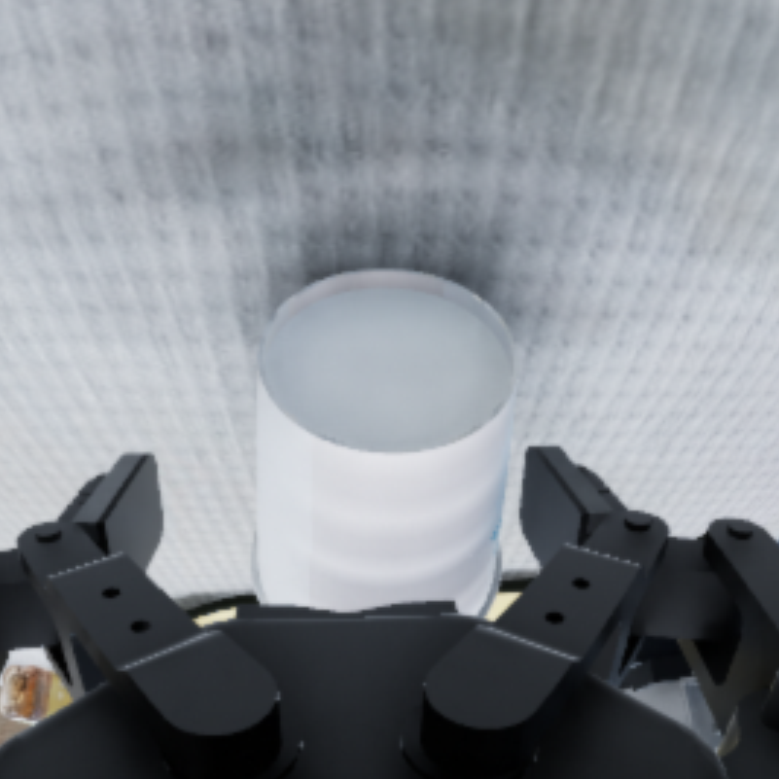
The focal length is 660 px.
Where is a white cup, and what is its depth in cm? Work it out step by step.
Position in the image: (407, 520)
Edges: (256, 435), (510, 446)
Size in pixels = √((510 - 256)² + (446 - 435)²) = 254 px
True size ≈ 5.0 cm
Distance = focal length · true size / size in pixels = 660 · 5.0 / 254 = 13.0 cm
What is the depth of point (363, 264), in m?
0.145
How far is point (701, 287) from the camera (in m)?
0.146
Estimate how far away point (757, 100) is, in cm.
10.3
